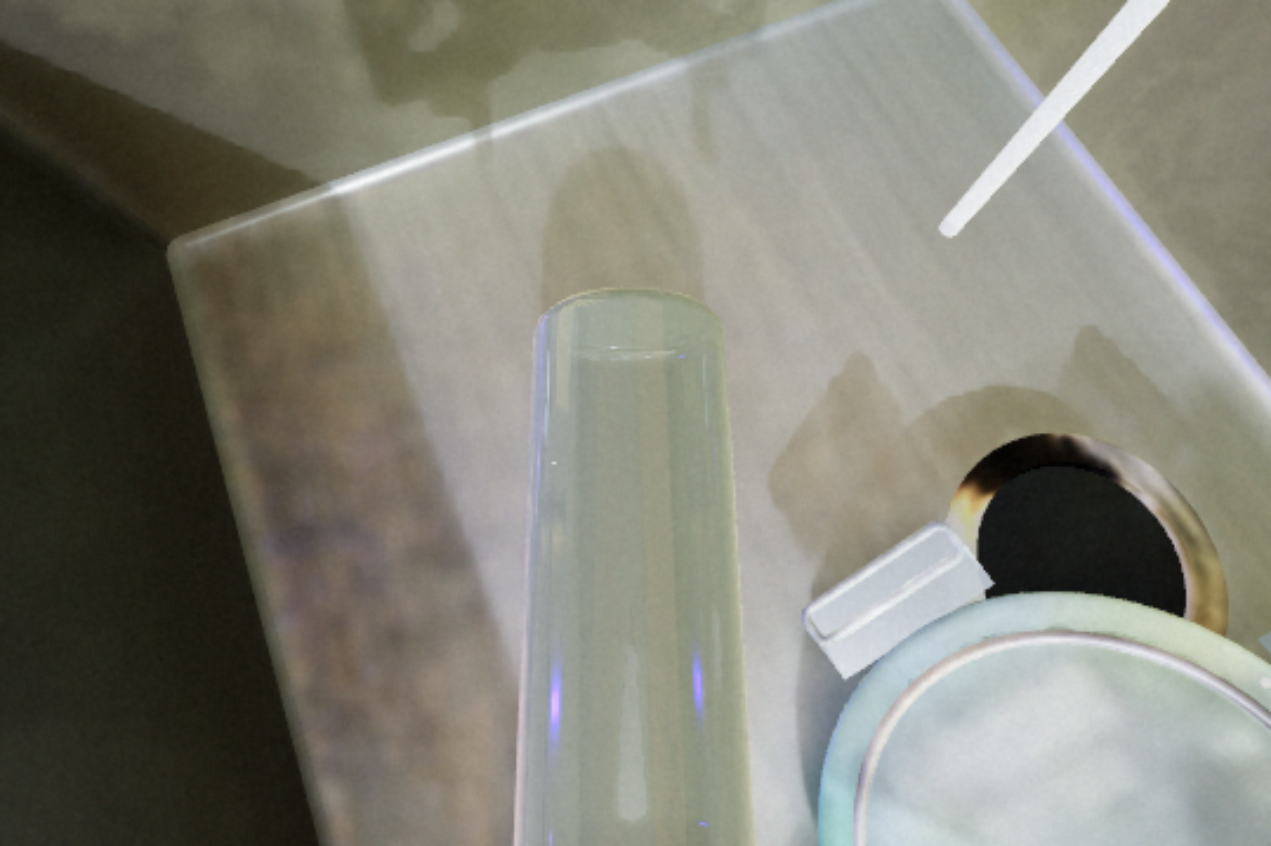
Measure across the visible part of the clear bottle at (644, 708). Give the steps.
Real span ~ 6.5 cm
Edge pixels: (518, 708), (747, 708)
Span in the image = 747 - 518 = 229 px
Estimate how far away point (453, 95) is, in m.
0.28
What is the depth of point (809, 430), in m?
0.27
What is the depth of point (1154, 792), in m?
0.19
